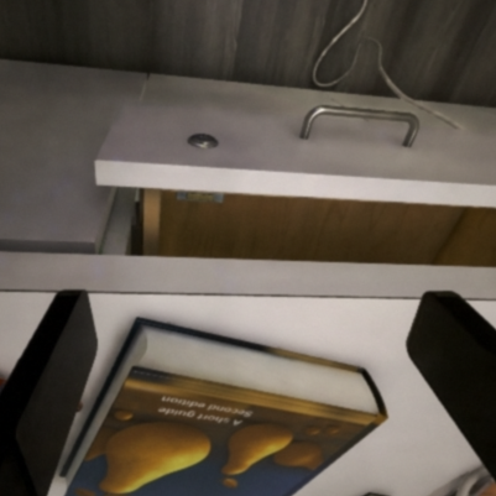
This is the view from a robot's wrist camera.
Could you work out the full three-part move from my fingertips to point column 175, row 405?
[a] left 1.2in; down 5.3in; forward 2.2in
[b] right 1.2in; up 5.3in; forward 2.2in
[c] right 1.2in; down 5.3in; forward 2.2in
[d] left 1.2in; up 5.3in; forward 2.2in
[a]
The hardcover book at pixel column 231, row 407: how far above or below the gripper axis, as the wrist camera sees it?
[a] down 5.6in
[b] up 5.6in
[a]
Determine whether point column 351, row 260 is positioned to the right of the gripper in the frame.
[a] Yes
[b] No
[a]
Moving forward 3in along where it's aimed, does the hand stay short of the hardcover book?
[a] Yes
[b] No
[b]
Looking down the gripper's axis, how far ahead of the tips is point column 351, row 260?
[a] 7.1in
[b] 11.0in
[b]
